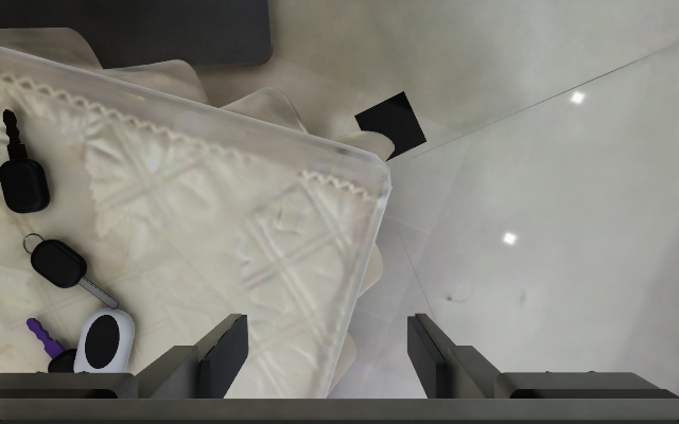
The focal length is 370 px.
lens-to-black car key at (18, 187) distance ... 24.3 cm
the black key fob at (62, 262)-the spot at pixel (173, 377) closer to camera ... the spot at pixel (173, 377)
the spot at pixel (15, 147) depth value ... 24.3 cm
the spot at pixel (160, 384) distance from lens ... 7.8 cm
distance between the spot at pixel (251, 59) and the spot at pixel (262, 13) ... 7.2 cm
sensor-to-spot at pixel (262, 13) distance ... 57.9 cm
real distance the black car key at (18, 187) to the black key fob at (62, 262) ... 5.6 cm
the spot at pixel (218, 380) camera distance ... 10.5 cm
